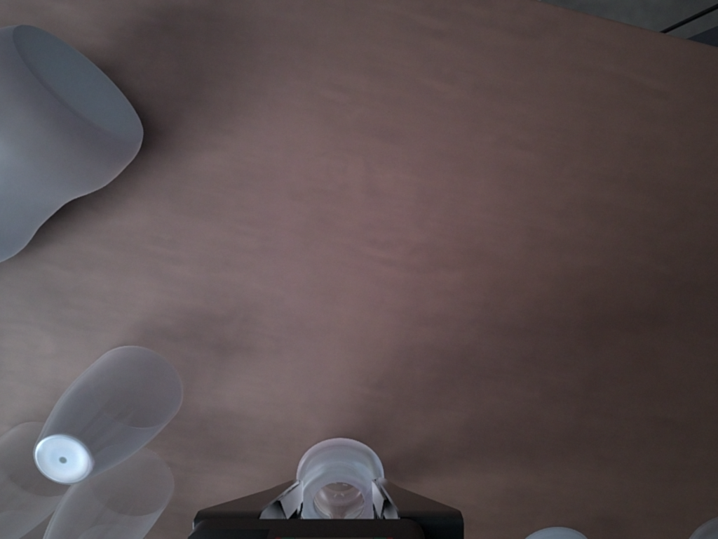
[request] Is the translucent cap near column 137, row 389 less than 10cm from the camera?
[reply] Nope.
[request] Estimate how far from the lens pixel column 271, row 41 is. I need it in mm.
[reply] 161
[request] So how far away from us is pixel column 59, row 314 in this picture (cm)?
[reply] 18.7
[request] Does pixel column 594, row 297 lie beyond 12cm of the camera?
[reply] Yep.
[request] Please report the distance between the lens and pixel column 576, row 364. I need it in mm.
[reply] 193
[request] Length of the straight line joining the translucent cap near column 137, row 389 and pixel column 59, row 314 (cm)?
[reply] 5.7
